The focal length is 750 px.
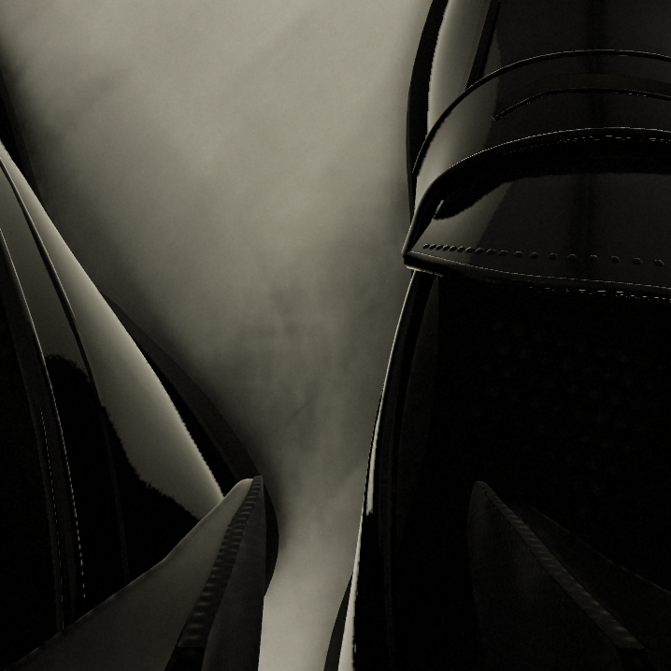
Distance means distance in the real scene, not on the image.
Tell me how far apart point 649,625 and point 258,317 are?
148mm

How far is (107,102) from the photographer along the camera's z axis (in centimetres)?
21.0

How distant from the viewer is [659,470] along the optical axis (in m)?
0.181

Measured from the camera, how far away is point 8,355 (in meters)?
0.174

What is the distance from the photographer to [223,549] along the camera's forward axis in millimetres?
84

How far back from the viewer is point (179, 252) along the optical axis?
0.204m

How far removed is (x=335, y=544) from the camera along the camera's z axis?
0.633ft

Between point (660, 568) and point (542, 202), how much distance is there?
10.4 centimetres

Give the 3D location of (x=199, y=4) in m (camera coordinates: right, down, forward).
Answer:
(-0.039, -0.096, 0.215)

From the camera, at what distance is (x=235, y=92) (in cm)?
21.1

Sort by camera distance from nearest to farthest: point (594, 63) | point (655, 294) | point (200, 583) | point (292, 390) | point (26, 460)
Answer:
point (200, 583)
point (655, 294)
point (594, 63)
point (26, 460)
point (292, 390)

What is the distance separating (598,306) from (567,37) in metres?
0.073

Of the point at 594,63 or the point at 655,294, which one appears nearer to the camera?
the point at 655,294

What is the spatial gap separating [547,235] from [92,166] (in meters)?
0.144

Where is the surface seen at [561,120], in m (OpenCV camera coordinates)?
(0.038, -0.036, 0.124)

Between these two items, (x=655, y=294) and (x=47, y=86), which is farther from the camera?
(x=47, y=86)

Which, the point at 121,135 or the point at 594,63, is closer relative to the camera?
the point at 594,63

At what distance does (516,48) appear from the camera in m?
0.149

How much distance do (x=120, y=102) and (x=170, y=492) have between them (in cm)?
13.1

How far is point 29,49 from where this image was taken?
0.212 metres

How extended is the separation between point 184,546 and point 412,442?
0.084 metres

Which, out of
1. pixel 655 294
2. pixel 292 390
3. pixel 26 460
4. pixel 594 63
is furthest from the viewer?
pixel 292 390

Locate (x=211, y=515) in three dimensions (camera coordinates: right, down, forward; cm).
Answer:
(-1.6, 2.3, 9.6)
